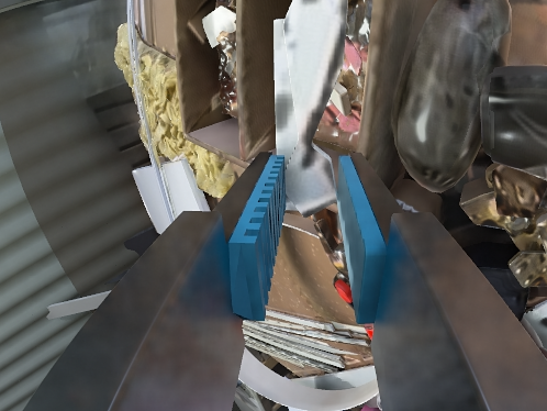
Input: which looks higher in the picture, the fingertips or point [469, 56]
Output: point [469, 56]
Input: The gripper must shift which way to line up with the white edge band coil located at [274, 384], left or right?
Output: left
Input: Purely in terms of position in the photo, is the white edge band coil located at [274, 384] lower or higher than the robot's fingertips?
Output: lower
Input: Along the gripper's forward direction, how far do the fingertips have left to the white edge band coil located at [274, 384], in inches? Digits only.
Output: 5.3
